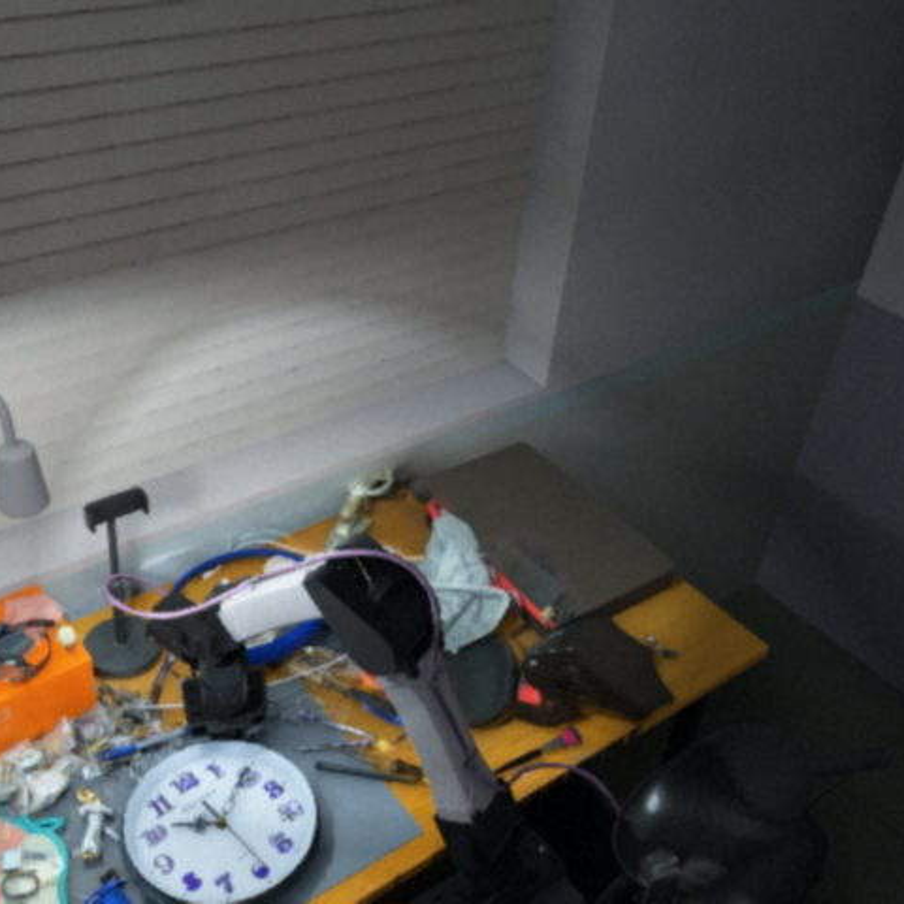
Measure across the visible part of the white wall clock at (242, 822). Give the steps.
Physical span ≈ 23.7 cm
Endpoints: (120, 822), (319, 822)
Apparent span = 319 − 120 = 199 px
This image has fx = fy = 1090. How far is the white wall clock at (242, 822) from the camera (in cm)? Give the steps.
Depth = focal length × physical span / apparent span = 1090 × 23.7 / 199 = 129.8 cm
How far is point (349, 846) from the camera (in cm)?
134.1
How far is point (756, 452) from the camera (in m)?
2.686
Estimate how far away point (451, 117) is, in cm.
171.7
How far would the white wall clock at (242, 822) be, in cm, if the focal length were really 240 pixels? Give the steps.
Depth = focal length × physical span / apparent span = 240 × 23.7 / 199 = 28.6 cm
